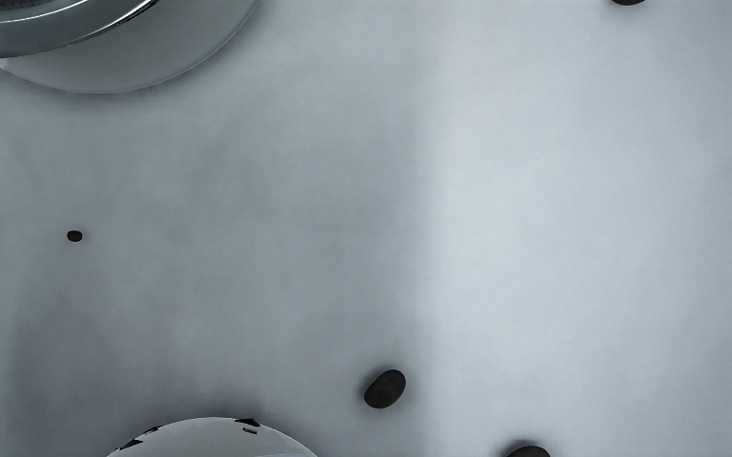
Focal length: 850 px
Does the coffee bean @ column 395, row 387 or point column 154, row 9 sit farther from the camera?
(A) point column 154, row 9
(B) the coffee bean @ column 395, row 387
(B)
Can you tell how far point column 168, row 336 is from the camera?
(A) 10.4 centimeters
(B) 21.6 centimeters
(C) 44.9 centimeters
(B)
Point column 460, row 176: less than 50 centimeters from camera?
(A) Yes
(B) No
(A)
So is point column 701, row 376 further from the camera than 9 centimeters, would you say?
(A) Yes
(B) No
(A)
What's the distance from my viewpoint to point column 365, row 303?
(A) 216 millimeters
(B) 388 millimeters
(A)
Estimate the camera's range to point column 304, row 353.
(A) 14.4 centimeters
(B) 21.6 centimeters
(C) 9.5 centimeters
(B)
